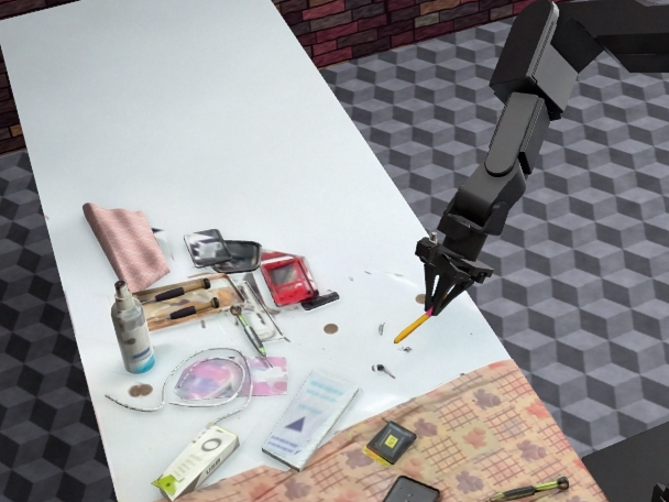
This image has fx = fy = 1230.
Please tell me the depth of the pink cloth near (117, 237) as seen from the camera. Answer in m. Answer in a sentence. The camera is 2.08 m from the pink cloth near (117, 237).
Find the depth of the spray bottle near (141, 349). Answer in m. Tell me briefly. 1.86 m.
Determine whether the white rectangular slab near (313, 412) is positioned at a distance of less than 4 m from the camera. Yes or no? Yes.
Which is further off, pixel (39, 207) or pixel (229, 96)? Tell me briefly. Pixel (39, 207).
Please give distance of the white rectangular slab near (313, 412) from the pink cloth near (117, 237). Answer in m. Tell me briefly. Around 0.50 m, point to point.
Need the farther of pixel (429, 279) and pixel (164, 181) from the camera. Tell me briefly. Pixel (164, 181), I'd say.
